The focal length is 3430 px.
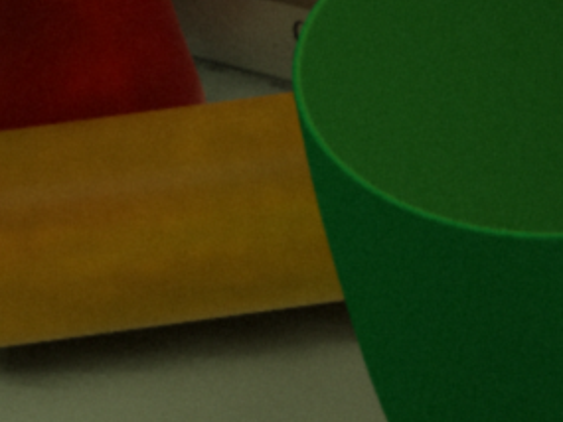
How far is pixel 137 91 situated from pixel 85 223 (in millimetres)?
38

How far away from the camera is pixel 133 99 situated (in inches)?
23.10

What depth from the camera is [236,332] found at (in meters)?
0.580

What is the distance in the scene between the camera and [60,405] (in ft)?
1.867

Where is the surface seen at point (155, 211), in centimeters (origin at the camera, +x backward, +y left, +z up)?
(-55.7, 2.1, 0.0)

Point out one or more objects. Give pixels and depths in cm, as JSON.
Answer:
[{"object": "yellow bottle", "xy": [119, 202], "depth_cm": 55.7}]

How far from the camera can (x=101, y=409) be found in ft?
1.863

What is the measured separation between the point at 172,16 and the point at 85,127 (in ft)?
0.116

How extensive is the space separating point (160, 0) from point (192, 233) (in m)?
0.049

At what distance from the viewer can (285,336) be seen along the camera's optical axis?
578 mm

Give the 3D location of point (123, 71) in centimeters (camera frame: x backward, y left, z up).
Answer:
(-58.2, 2.7, 2.4)

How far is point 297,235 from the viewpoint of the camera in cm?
55.9

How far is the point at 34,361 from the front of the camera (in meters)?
0.577

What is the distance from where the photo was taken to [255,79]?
62.9 centimetres

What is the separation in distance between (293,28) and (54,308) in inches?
3.27
